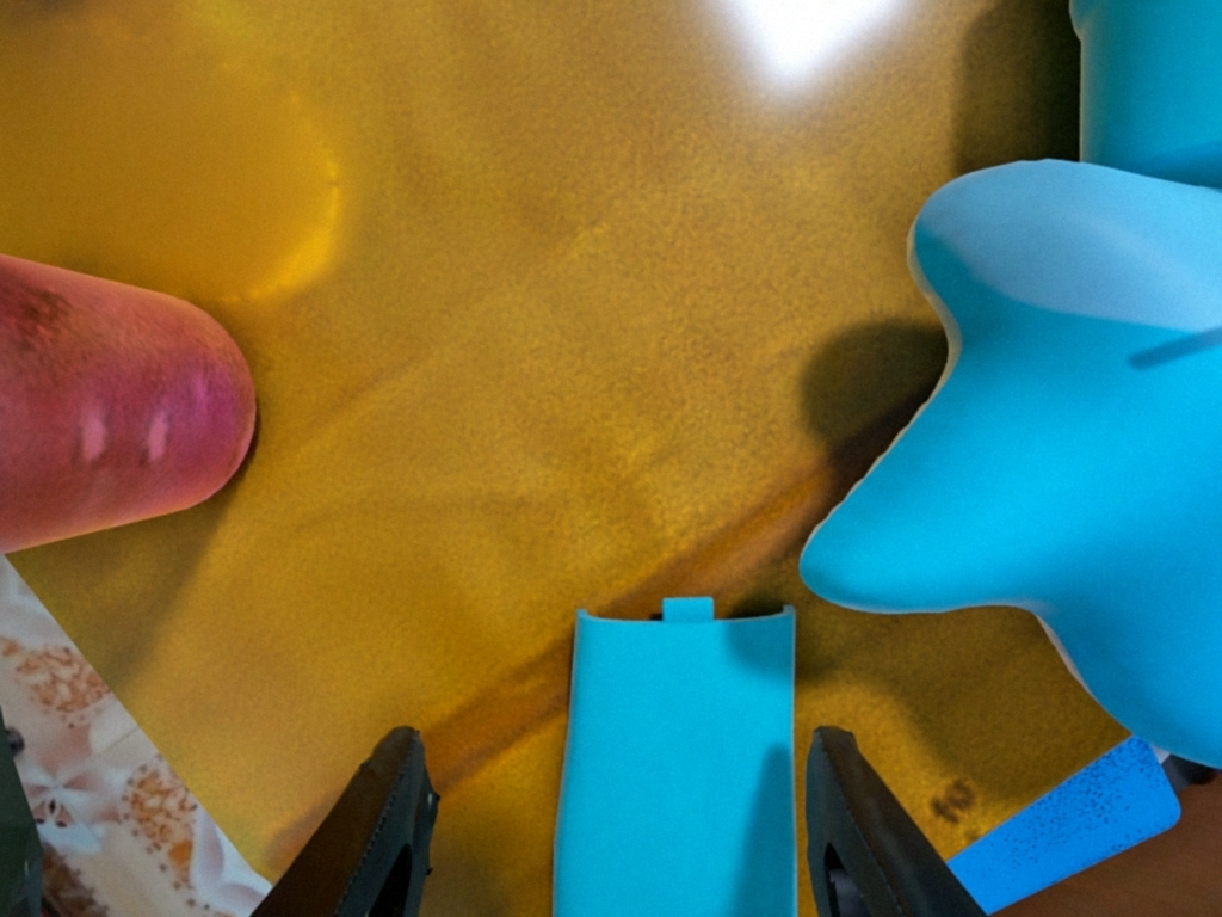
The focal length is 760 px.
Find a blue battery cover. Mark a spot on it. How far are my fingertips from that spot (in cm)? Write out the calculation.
Where the fingertips would meet: pixel (617, 753), depth ≈ 11.0 cm
Blue battery cover: pixel (667, 775), depth ≈ 11.9 cm
Forward = object depth - fingertip depth = 11.9 - 11.0 = 0.9 cm
Right of the fingertips ≈ 0.8 cm
Down from the fingertips ≈ 0.7 cm
Total distance = √(forward² + right² + down²) = √(0.9² + 0.8² + 0.7²) = 1.4 cm
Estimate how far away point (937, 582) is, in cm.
8.2
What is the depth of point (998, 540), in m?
0.080
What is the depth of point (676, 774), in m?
0.119
